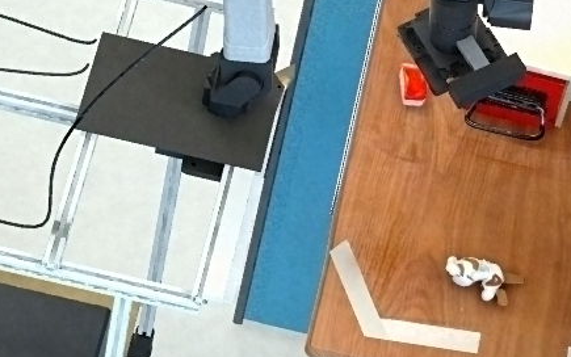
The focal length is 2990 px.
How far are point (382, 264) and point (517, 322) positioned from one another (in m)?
0.176

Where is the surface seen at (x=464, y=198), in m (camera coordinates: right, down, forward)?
(0.219, 0.025, 3.672)

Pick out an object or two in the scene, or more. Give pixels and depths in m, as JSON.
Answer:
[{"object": "plush puppy", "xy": [457, 269], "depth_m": 3.563}, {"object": "drawer", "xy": [542, 89], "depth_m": 3.711}]

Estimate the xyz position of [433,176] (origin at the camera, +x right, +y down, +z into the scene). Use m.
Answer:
(0.183, -0.002, 3.687)

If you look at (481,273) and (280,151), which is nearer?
(481,273)

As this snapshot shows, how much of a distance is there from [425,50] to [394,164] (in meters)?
0.193

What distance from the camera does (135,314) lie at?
427.4 centimetres

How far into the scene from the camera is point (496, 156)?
372.3 cm

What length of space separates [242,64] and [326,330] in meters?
0.336

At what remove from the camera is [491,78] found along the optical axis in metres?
3.493

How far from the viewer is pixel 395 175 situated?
12.073 ft

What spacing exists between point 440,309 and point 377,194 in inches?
7.17

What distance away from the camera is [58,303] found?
389.0cm

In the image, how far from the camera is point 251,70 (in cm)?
358.4

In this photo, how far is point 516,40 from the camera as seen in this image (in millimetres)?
3711

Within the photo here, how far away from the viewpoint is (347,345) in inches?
137.93

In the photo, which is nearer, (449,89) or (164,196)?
(449,89)
